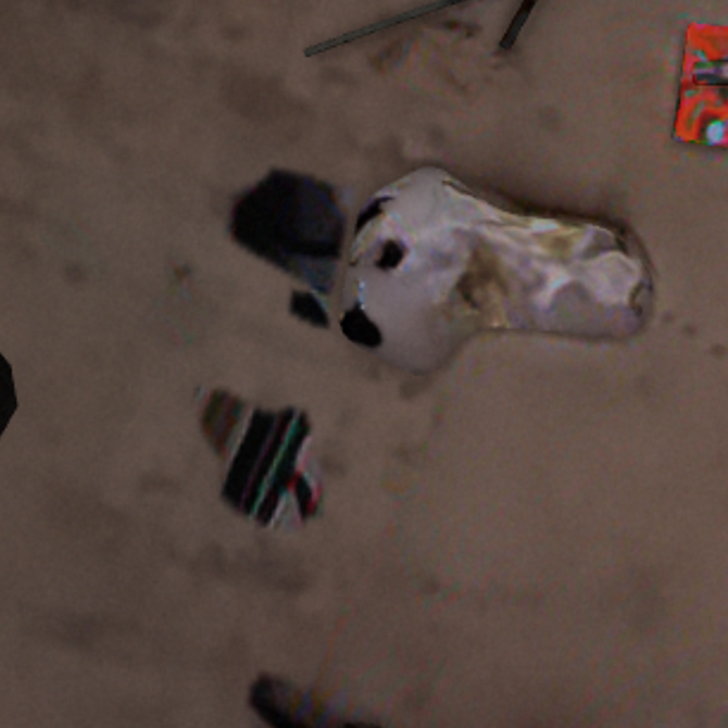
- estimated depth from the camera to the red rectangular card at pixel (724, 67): 808 millimetres.
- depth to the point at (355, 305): 788 millimetres.
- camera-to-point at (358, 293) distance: 788 millimetres.
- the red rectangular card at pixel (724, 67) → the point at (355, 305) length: 243 millimetres.
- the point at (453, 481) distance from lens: 804 millimetres.
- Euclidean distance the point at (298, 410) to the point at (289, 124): 153 millimetres.
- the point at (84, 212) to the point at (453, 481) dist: 241 millimetres.
